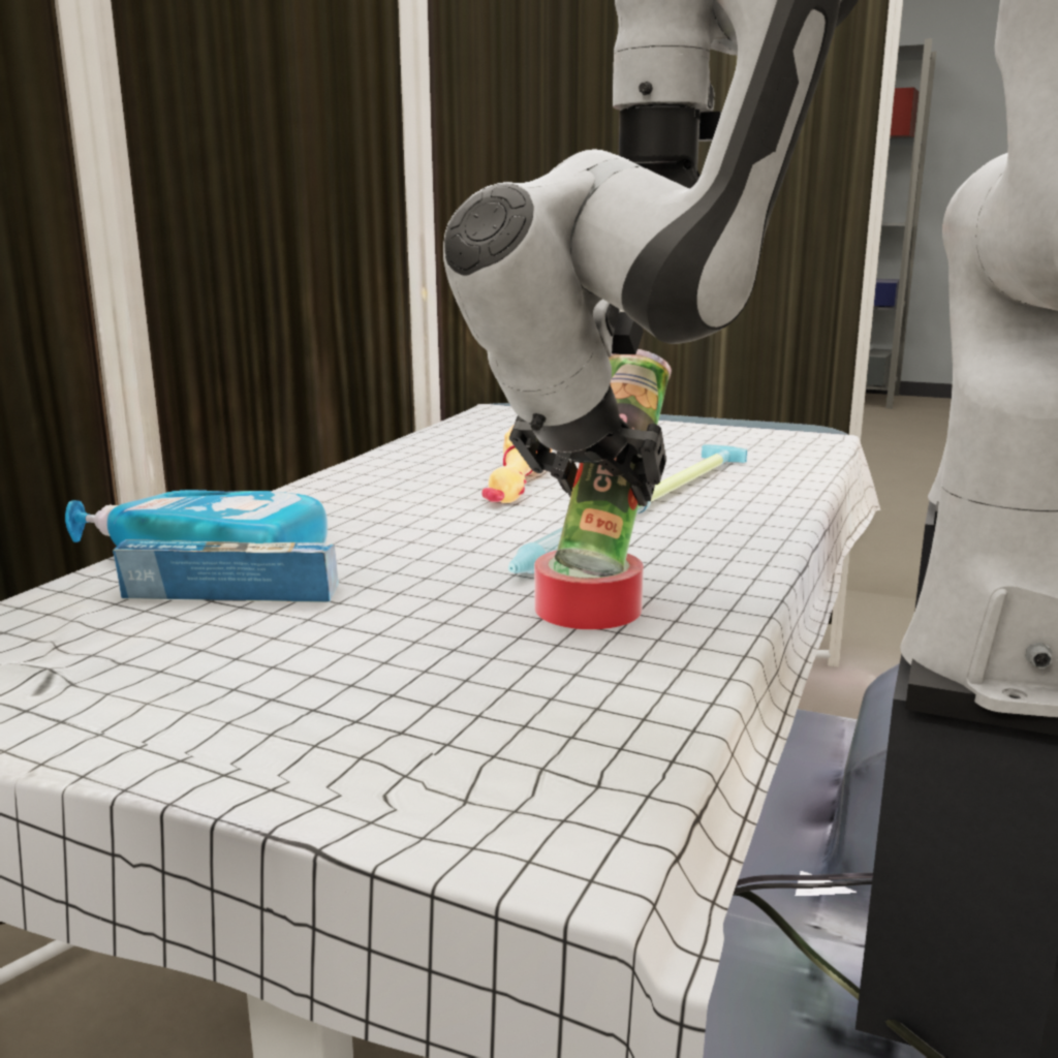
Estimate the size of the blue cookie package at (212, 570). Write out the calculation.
True span ≈ 21.0 cm
Edges: (115, 569), (337, 573)
Span in pixels = √((337 − 115)² + (573 − 569)²) = 222 px
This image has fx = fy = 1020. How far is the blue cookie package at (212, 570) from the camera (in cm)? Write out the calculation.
Depth = focal length × true span / span in pixels = 1020 × 21.0 / 222 = 96.5 cm
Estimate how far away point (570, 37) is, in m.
1.933
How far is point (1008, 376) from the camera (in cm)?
71.9
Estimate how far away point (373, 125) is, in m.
1.778
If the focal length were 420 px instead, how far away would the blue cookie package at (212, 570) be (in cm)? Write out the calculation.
Depth = focal length × true span / span in pixels = 420 × 21.0 / 222 = 39.7 cm
